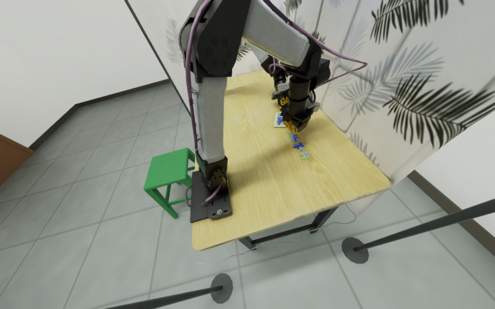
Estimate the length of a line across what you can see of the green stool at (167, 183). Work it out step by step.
Real size ≈ 42.8 cm
Opposite edges: (161, 206), (177, 149)
Size in pixels = √((177 − 161)² + (206 − 149)²) = 59 px
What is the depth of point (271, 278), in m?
0.886
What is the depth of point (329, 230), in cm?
99.2
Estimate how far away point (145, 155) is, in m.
1.799
